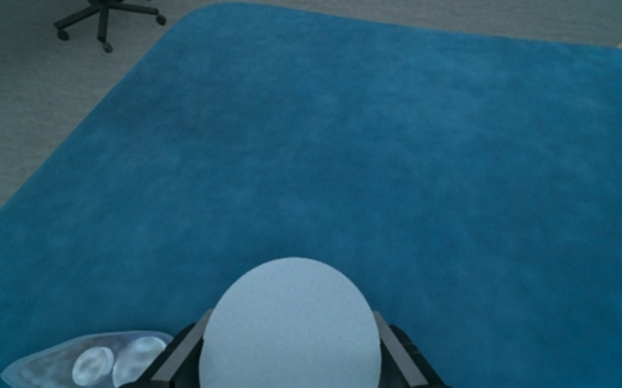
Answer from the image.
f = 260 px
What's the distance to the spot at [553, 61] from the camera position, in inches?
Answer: Maybe 10.0 in.
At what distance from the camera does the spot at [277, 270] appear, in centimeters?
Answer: Somewhere near 9.6 cm.
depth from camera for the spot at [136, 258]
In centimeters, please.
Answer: 17.3 cm from the camera.
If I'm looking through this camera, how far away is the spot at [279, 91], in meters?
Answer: That's 0.248 m.
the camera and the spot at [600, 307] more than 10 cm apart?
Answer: Yes.
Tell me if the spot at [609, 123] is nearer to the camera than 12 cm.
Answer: No.
